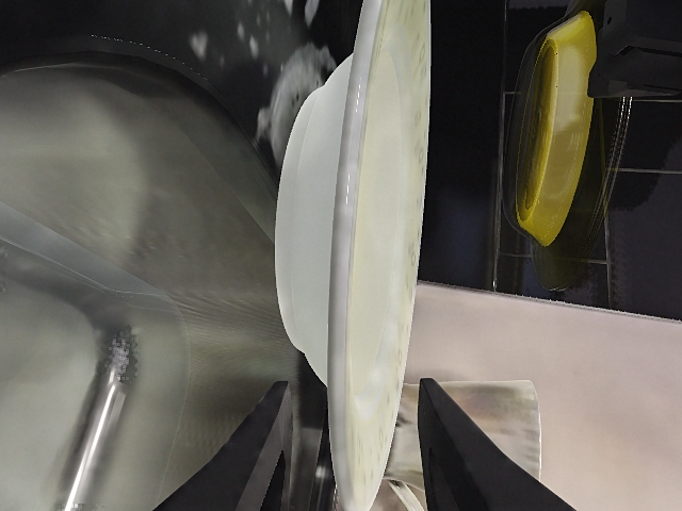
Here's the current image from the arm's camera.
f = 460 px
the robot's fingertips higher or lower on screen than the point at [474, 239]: lower
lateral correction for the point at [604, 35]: right
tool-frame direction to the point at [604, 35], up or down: up
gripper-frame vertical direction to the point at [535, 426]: down
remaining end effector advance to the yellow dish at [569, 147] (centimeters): 19
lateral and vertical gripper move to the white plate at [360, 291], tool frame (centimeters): right: 1 / down: 5
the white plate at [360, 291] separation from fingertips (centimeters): 14
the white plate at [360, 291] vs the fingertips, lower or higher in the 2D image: higher
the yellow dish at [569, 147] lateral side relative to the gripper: right
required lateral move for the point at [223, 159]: left
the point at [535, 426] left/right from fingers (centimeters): right: 11
